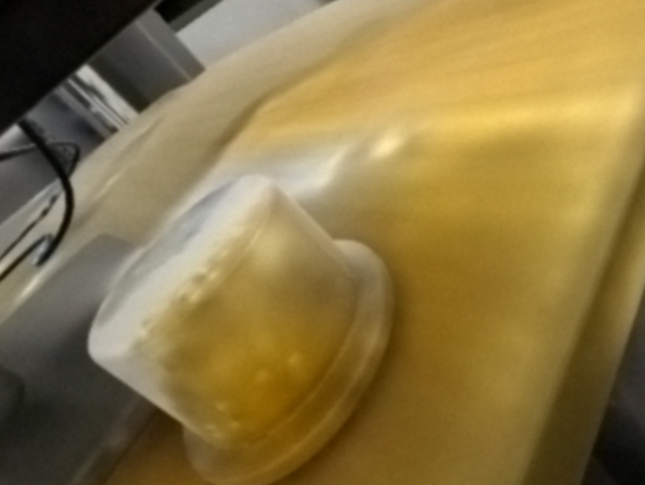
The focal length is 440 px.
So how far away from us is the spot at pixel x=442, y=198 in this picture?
Approx. 138 millimetres
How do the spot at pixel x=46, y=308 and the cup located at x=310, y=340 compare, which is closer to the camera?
The cup located at x=310, y=340
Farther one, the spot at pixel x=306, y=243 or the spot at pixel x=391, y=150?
The spot at pixel x=391, y=150
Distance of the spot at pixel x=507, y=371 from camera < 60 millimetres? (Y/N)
N
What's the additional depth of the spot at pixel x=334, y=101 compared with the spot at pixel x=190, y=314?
Approx. 176 millimetres
